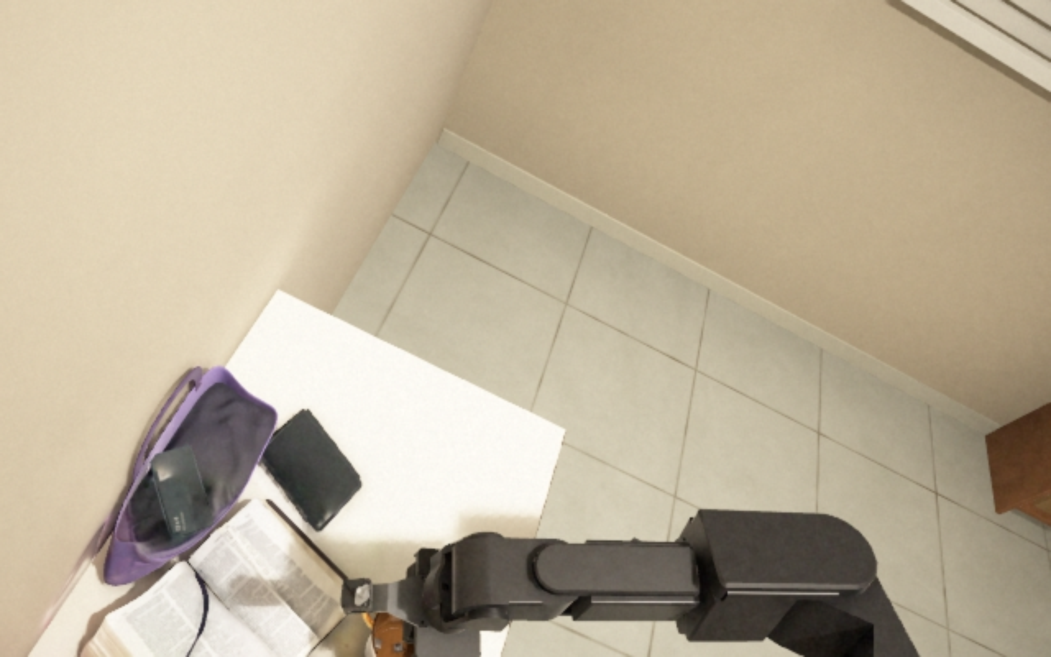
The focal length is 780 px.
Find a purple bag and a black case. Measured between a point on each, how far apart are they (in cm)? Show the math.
Purple bag: pixel (202, 419), depth: about 88.9 cm
Black case: pixel (319, 480), depth: about 95.7 cm
Difference in the image plane: about 14.2 cm
Depth difference = 95.7 - 88.9 = 6.8 cm
Total distance = sqrt(difference in the image plane^2 + depth difference^2) = sqrt(14.2^2 + 6.8^2) = 15.7 cm
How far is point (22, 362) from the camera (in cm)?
44.8
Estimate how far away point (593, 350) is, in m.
2.27
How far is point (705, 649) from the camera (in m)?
1.89
